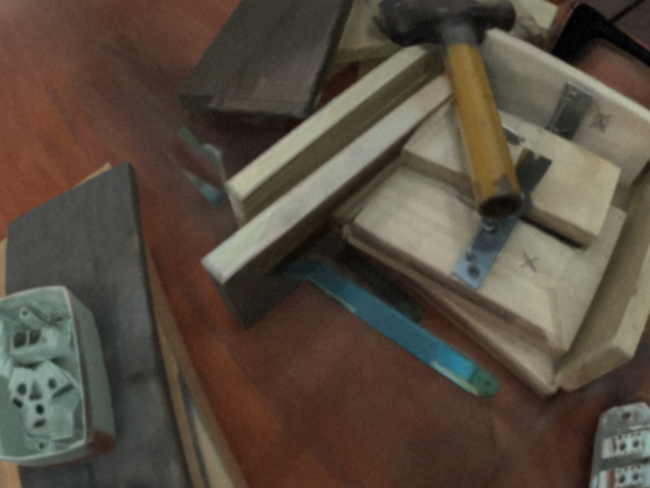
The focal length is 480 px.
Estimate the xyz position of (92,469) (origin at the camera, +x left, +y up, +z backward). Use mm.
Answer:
(114, -111, -199)

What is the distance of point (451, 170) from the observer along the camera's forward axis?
11.78 inches

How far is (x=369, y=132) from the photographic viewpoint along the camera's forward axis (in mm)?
294

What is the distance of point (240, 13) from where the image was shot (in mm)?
353

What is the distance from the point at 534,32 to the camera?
0.37 metres

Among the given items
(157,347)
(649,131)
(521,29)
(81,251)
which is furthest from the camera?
(521,29)

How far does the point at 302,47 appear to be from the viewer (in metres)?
0.33

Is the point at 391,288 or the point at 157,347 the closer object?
the point at 157,347

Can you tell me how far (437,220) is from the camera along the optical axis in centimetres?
30.3

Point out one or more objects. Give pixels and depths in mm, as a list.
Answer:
- pale wooden slat (295, 241): 274 mm
- hammer (473, 105): 289 mm
- grey board (290, 13): 350 mm
- off-white electrical module (633, 461): 236 mm
- pale green socket box (22, 391): 190 mm

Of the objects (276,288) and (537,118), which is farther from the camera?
(537,118)

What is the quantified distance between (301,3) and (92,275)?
0.865ft

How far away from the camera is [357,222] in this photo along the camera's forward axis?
0.30 metres

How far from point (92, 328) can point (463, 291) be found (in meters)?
0.21

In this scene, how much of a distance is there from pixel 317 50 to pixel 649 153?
0.26 metres

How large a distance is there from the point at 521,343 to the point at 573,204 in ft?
0.32

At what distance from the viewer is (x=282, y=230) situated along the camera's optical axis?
0.26 m

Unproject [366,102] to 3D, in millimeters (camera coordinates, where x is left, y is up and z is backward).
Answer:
(-28, 95, -313)
